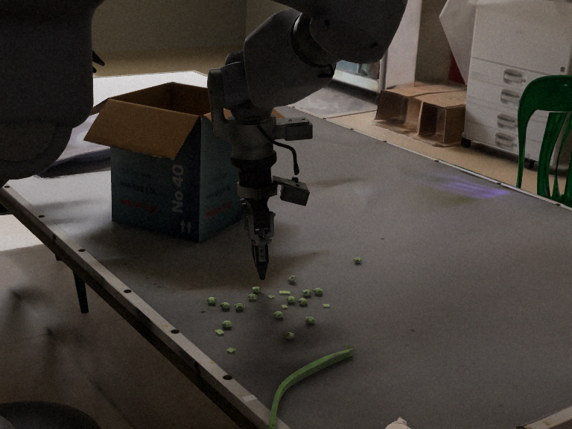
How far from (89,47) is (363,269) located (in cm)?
62.4

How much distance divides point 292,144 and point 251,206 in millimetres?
979

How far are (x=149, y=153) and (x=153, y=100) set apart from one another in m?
0.253

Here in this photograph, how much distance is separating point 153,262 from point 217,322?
25.3cm

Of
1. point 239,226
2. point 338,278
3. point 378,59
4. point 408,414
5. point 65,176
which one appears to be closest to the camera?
point 378,59

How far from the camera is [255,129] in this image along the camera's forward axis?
129.1 cm

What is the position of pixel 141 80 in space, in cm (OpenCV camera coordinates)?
(-49.3, -45.5, 303.1)

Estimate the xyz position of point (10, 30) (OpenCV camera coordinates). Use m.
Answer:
(-0.332, -0.223, 1.074)

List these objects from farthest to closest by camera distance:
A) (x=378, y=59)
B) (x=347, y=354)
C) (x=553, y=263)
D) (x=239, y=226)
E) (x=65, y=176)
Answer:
(x=65, y=176) → (x=239, y=226) → (x=553, y=263) → (x=347, y=354) → (x=378, y=59)

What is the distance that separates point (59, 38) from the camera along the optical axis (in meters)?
1.108

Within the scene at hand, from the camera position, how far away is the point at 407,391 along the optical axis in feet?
3.751

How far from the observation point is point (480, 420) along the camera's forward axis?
1.085m

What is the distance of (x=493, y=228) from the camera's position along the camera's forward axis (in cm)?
175.6

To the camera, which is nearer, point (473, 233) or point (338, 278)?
point (338, 278)

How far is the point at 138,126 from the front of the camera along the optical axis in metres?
1.556

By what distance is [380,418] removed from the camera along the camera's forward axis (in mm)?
1080

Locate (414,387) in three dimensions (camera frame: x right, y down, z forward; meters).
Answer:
(0.166, 0.224, 1.153)

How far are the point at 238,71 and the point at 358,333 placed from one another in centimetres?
41.4

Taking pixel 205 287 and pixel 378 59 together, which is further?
pixel 205 287

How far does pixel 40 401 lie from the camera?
1.641m

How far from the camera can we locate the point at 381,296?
1420mm

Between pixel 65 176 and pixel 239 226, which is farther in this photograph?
pixel 65 176

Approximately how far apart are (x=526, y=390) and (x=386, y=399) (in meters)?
0.190
